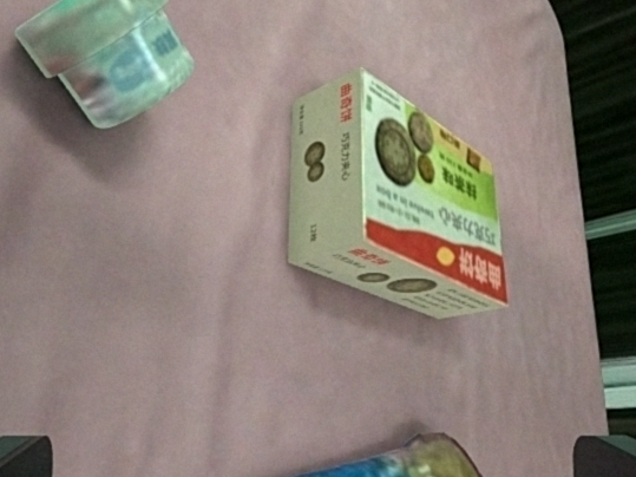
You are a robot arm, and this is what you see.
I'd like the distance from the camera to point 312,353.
340mm
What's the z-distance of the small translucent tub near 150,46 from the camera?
235mm
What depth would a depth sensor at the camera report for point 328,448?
333mm
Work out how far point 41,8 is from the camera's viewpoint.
259mm
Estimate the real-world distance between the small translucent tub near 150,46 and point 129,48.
8mm
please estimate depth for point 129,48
230mm
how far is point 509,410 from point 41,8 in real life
406mm
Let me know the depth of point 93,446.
235mm
